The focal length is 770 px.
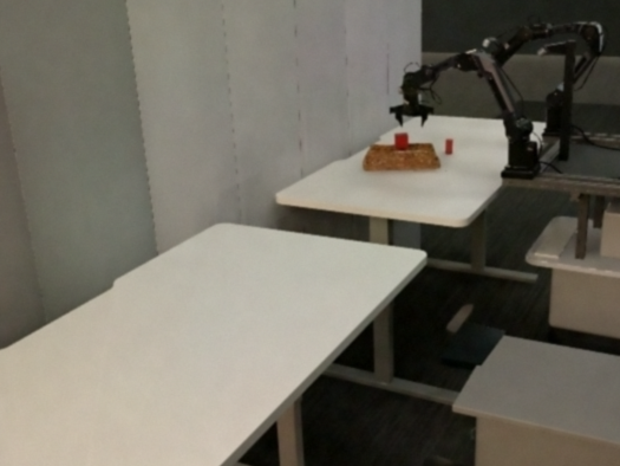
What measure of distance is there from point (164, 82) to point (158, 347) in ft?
2.638

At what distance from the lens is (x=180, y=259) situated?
215.2 cm

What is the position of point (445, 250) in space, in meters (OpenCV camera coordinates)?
(0.728, 0.092, 4.130)

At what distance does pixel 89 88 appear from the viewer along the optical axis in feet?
6.227

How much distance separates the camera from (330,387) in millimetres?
2909

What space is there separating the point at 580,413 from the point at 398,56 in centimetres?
207.1

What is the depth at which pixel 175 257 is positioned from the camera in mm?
2170

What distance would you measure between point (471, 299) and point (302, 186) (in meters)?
1.188

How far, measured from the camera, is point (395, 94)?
352.4 centimetres

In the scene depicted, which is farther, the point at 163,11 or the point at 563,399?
the point at 163,11

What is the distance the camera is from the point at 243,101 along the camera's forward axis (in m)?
2.467

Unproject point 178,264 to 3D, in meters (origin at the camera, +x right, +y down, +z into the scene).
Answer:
(-0.358, 0.086, 2.119)

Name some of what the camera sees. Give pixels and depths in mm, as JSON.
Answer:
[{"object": "brown wicker basket", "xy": [426, 150], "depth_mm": 2889}]

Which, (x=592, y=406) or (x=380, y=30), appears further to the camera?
(x=380, y=30)

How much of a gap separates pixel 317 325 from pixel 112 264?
63.7cm

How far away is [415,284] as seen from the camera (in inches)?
147.16

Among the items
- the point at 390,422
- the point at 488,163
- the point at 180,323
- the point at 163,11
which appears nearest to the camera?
the point at 180,323

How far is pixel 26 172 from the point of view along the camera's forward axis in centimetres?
177.1
